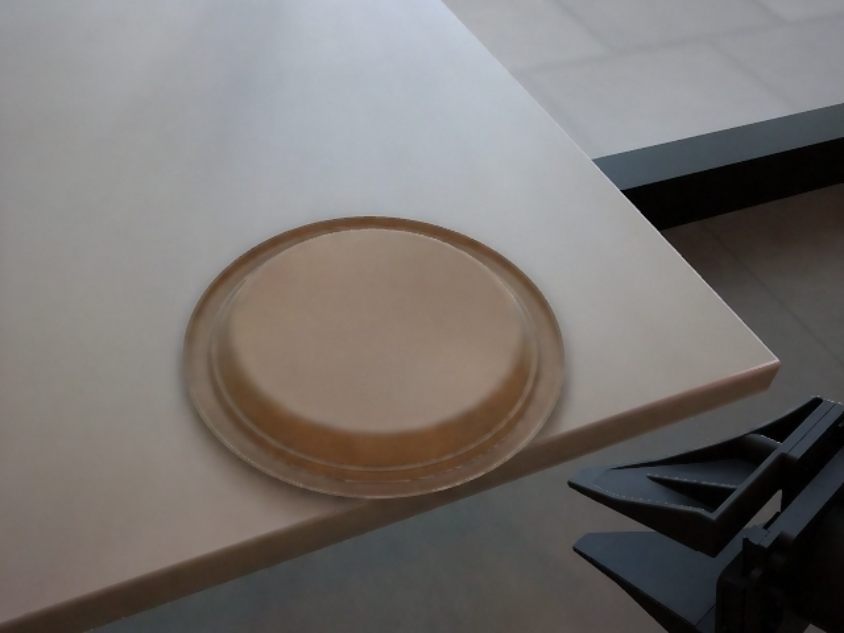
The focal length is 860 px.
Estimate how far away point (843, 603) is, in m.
0.344
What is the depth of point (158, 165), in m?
0.643
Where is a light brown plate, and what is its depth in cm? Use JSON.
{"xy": [273, 368], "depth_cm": 48.2}
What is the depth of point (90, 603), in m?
0.408
